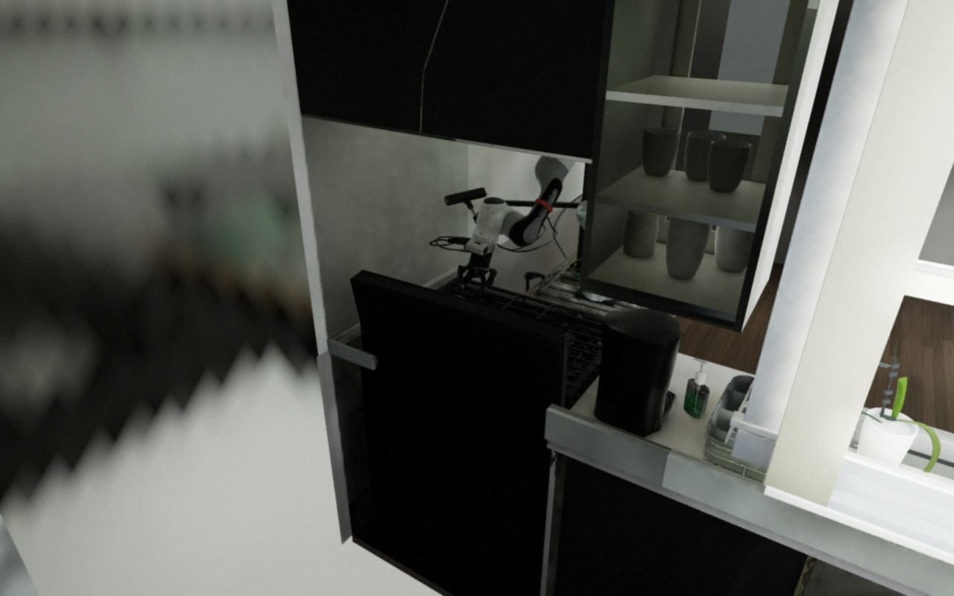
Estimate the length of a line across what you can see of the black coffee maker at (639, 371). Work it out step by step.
True span ≈ 19.4 cm
Edges: (600, 368), (672, 375)
Span in pixels = √((672 − 600)² + (375 − 368)²) = 72 px
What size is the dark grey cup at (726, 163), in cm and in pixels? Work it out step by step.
True span ≈ 12.6 cm
Edges: (721, 192), (732, 139)
Span in pixels = √((732 − 721)² + (192 − 139)²) = 54 px
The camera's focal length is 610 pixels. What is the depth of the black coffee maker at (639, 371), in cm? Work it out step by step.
Distance = focal length × true span ÷ span in pixels = 610 × 19.4 ÷ 72 = 164.4 cm
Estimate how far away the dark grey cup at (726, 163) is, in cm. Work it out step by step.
Distance = focal length × true span ÷ span in pixels = 610 × 12.6 ÷ 54 = 142.3 cm
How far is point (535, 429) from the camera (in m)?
1.829
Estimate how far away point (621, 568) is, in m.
1.777
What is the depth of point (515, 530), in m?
2.054
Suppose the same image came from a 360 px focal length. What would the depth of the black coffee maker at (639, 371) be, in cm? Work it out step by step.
Distance = focal length × true span ÷ span in pixels = 360 × 19.4 ÷ 72 = 97.0 cm
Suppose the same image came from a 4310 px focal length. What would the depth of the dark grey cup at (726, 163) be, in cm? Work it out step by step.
Distance = focal length × true span ÷ span in pixels = 4310 × 12.6 ÷ 54 = 1005.7 cm
